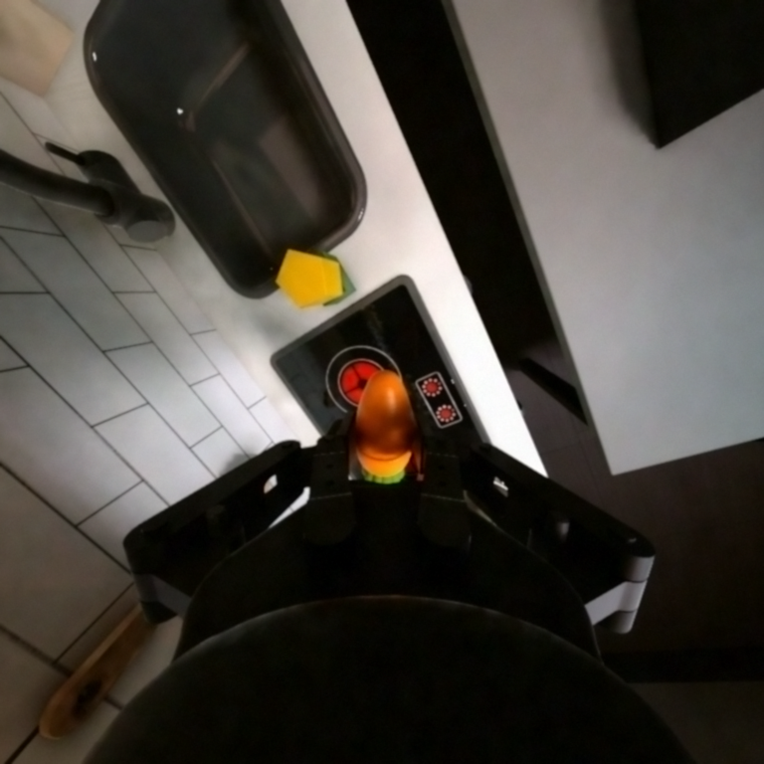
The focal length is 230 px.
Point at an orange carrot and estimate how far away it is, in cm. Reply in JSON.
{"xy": [386, 406], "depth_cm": 11.8}
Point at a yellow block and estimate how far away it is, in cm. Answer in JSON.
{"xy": [300, 271], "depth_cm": 16.8}
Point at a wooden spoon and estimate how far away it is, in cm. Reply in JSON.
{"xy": [107, 665], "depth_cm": 11.6}
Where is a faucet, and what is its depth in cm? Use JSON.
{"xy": [26, 174], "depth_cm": 15.6}
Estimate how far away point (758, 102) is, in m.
0.231
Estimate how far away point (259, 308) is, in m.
0.265
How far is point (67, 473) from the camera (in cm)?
14.4
